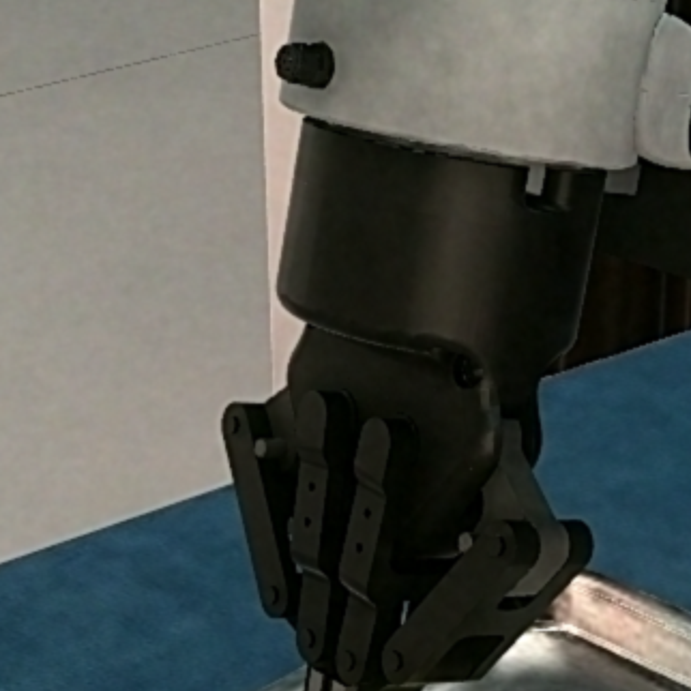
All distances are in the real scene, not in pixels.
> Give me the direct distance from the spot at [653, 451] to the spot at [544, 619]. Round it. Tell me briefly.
Estimated: 15 centimetres.
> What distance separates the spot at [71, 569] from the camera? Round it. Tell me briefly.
Maybe 95 centimetres.
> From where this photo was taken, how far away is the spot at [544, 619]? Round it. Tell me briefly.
Approximately 90 centimetres.
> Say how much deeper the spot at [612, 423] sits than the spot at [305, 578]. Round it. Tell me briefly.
38 centimetres farther.
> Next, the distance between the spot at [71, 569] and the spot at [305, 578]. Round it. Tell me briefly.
It's about 29 centimetres.
